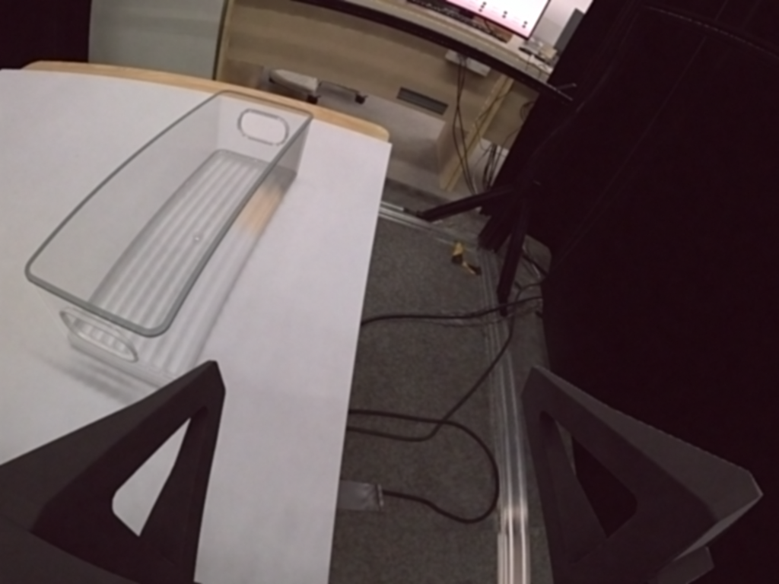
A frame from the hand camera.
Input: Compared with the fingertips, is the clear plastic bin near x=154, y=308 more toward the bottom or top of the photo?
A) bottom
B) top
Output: B
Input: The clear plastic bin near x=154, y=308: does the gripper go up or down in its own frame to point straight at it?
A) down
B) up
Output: A
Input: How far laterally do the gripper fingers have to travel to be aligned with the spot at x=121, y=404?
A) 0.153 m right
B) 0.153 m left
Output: B
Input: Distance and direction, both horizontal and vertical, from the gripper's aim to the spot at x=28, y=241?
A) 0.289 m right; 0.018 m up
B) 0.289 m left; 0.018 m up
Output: B
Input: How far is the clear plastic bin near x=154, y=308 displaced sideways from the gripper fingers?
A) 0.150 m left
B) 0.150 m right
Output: A
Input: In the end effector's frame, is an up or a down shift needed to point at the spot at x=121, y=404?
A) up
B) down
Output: B
